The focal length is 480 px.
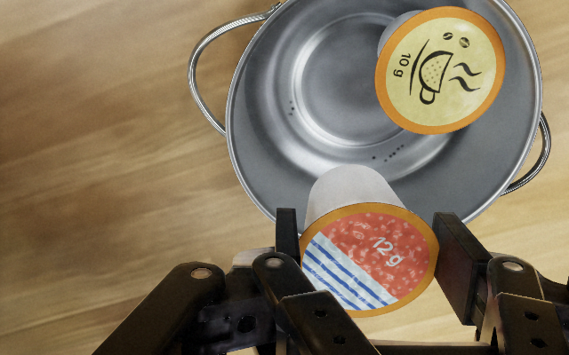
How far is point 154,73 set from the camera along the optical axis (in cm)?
23.1

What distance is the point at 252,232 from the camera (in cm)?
27.7

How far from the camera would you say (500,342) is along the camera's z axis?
9.4 centimetres

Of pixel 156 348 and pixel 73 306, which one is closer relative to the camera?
pixel 156 348

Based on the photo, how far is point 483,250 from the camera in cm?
13.9

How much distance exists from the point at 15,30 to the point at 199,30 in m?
0.085

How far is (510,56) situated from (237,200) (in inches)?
5.96

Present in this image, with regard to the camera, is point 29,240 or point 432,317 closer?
point 29,240

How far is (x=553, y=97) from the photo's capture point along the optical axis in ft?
0.779

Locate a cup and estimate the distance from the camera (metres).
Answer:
[457,59], 0.182 metres

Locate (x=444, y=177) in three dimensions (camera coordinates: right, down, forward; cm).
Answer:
(7.8, 0.0, 23.3)

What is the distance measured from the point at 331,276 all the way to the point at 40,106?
0.171 metres

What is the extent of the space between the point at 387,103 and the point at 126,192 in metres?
0.152

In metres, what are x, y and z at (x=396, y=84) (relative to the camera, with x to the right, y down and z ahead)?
(0.044, -0.036, 0.187)

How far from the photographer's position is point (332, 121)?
0.792 feet

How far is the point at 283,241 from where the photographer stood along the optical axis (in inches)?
5.58

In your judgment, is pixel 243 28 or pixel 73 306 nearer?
pixel 243 28

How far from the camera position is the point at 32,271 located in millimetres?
290
